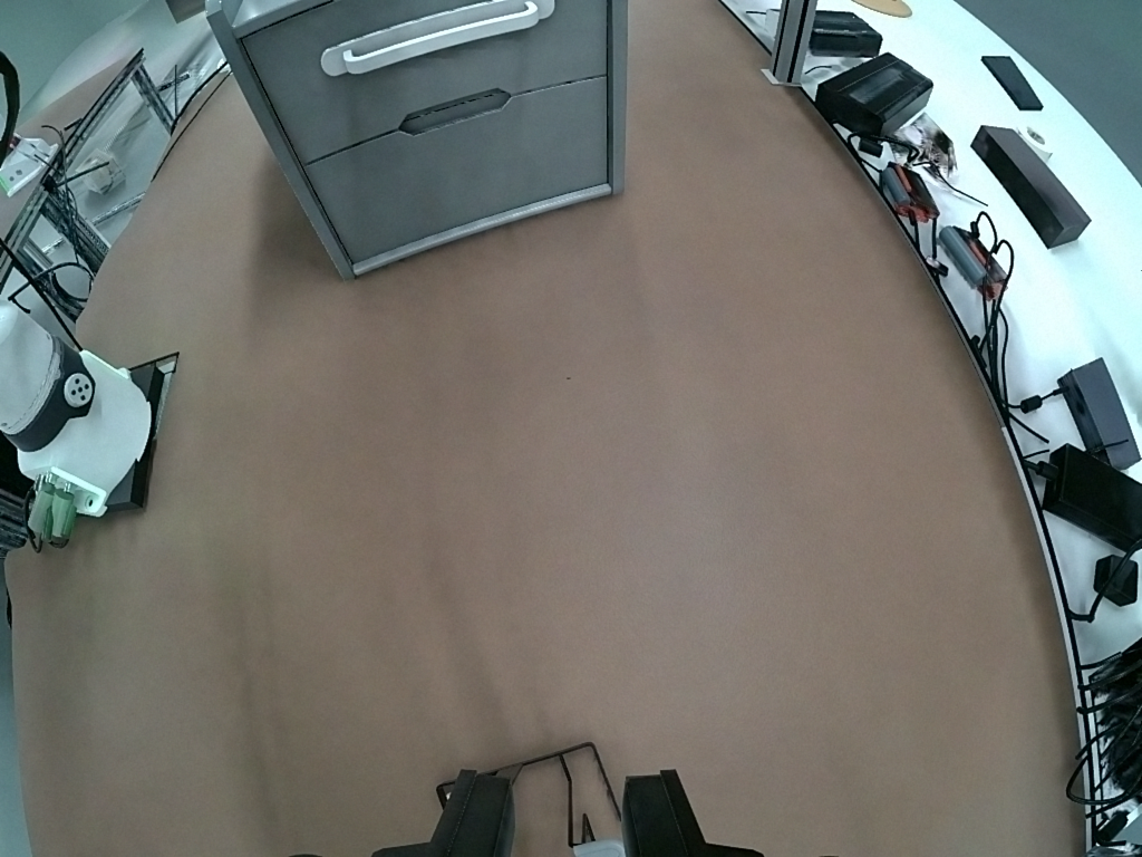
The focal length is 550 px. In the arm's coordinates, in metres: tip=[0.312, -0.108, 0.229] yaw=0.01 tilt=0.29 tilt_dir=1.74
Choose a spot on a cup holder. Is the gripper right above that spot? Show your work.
Cup holder: pixel (611, 844)
Going straight down, the gripper lands at: (587, 717)
Offset right in the image ≈ 0.015 m
Offset up in the image ≈ -0.054 m
Image right, in the arm's axes = (cos(yaw), sin(yaw)) = (cos(0.01), sin(0.01)) = (1.000, 0.010)
Image up, in the arm's axes = (-sin(yaw), cos(yaw)) = (-0.010, 1.000)
Move = offset right × image right + offset up × image up = 0.015 × (1.000, 0.010) + (-0.054) × (-0.010, 1.000) = (0.016, -0.054) m
Goal = tip + move = (0.312, -0.108) + (0.016, -0.054) = (0.328, -0.162) m
Length of the move = √(0.016² + (-0.054)²) = 0.056 m
Lined up (within 0.02 m)? 0.056 ≥ 0.02, so no
